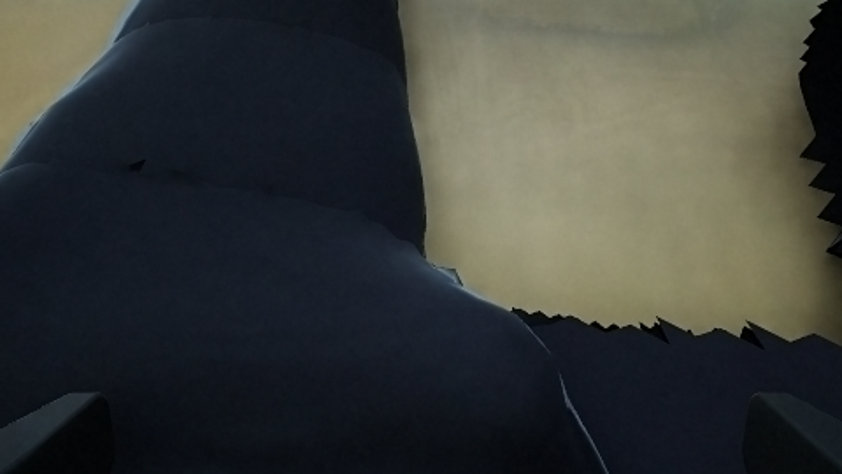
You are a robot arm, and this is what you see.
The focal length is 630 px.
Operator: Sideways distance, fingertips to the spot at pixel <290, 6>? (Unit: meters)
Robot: 0.050 meters left
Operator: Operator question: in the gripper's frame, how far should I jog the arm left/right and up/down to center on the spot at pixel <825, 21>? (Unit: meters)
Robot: 0.150 meters right and 0.040 meters up
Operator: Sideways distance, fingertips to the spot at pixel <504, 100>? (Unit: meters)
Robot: 0.028 meters right
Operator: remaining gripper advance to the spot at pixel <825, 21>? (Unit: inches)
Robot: About 7.0 inches
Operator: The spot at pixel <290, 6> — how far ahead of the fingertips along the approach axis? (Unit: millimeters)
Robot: About 162 millimeters
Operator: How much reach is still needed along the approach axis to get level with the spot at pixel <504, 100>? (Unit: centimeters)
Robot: About 17.8 centimeters
